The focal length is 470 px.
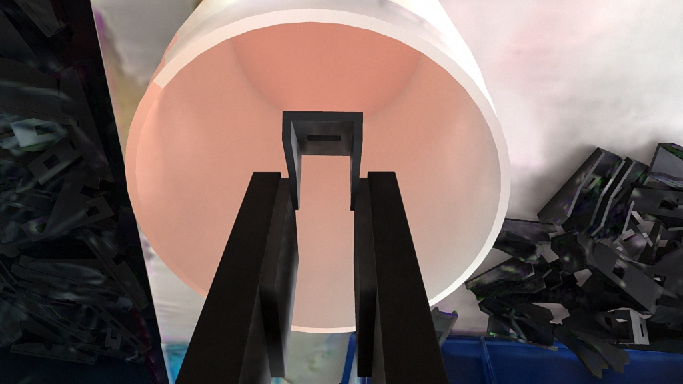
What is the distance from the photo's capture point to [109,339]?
445 millimetres

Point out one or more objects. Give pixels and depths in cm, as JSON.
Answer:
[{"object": "black bracket", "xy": [302, 135], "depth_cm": 9.4}]

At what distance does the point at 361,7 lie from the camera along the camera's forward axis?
7.7cm

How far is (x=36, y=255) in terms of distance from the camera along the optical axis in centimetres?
36.5

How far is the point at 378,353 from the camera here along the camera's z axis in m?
0.078

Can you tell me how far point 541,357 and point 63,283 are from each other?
14.23 inches

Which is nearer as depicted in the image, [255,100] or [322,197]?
[322,197]

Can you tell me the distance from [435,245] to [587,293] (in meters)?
0.187

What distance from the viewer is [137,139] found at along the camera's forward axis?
87 mm

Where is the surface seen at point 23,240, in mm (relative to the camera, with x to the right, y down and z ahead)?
(-246, 37, 361)

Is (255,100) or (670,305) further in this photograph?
(670,305)

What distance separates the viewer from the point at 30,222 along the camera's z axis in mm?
324

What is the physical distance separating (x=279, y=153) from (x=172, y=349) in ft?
0.655

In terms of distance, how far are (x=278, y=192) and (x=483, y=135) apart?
50 millimetres

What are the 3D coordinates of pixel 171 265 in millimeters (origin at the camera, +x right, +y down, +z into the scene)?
(-39, 17, 106)

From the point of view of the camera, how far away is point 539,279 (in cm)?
26.3

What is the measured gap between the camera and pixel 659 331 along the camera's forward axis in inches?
11.15

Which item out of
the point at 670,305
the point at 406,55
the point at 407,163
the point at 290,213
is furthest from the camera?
the point at 670,305
